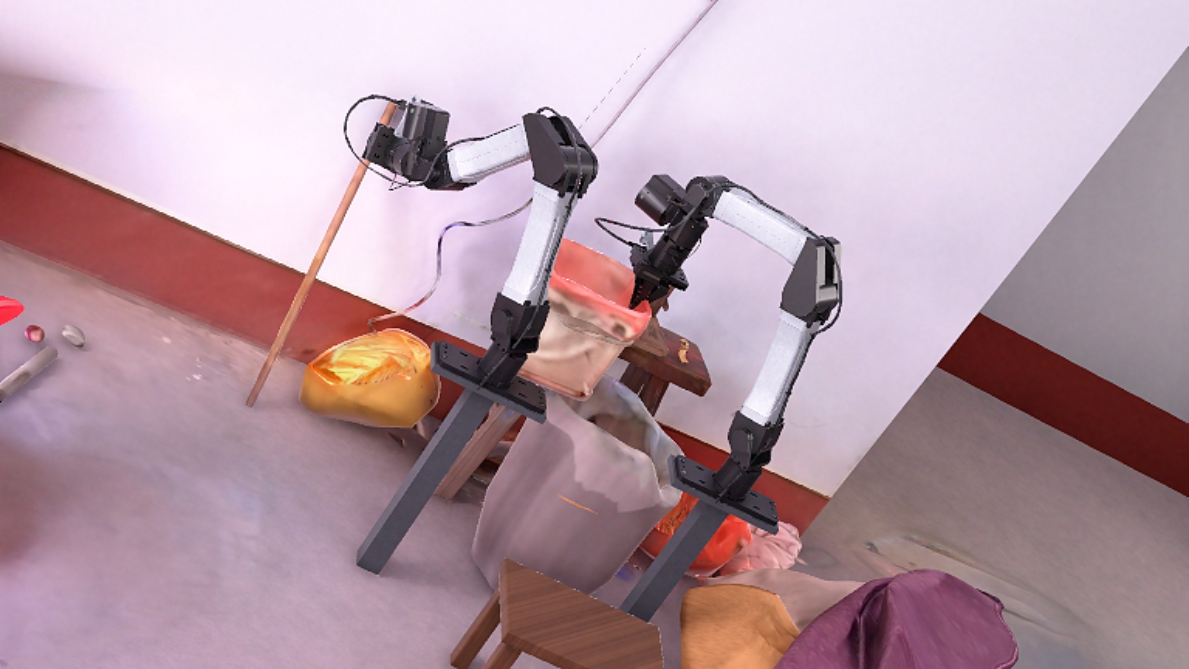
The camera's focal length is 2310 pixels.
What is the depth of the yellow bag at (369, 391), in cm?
431.9
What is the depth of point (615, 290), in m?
4.037
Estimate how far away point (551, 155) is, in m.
3.640
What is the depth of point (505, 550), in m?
4.056
